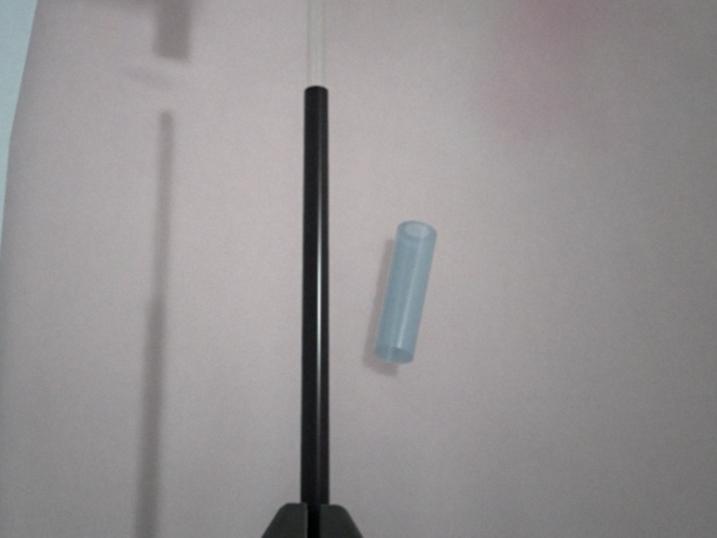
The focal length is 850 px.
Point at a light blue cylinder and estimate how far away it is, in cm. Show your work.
Position in the image: (402, 278)
Endpoints: (392, 362), (418, 221)
Apparent size = √((418 - 392)² + (362 - 221)²) = 143 px
Real size ≈ 3.5 cm
Depth = focal length × real size / apparent size = 850 × 3.5 / 143 = 20.8 cm
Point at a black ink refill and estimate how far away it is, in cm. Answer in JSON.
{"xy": [314, 124], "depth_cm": 12.9}
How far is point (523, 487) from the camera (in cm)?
19.6
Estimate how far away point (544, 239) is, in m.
0.230
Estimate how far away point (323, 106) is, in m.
0.130
